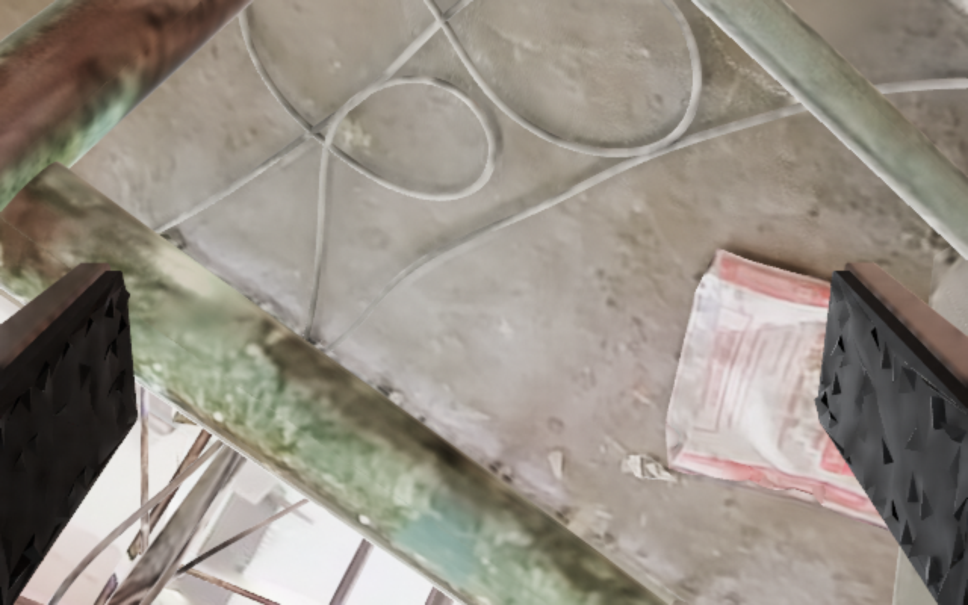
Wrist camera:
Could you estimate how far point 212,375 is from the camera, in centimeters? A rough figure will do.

The depth is 35 cm.

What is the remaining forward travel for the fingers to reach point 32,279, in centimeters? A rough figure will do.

Point 32,279: 17 cm.

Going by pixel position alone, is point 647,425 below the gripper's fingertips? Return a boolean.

True.

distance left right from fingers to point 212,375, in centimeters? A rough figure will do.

Maybe 8 cm to the left.

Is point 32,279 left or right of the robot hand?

My answer: left.

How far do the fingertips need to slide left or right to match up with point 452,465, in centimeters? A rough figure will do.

Roughly 1 cm to the left for point 452,465.

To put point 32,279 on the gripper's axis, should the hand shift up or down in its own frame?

Move down.

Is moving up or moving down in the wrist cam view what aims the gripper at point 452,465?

Down, in its own frame.

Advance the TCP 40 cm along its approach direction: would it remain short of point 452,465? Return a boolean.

false

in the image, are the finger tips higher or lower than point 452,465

The finger tips are higher in the image.

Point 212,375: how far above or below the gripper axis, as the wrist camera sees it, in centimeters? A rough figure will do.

You need 8 cm down.

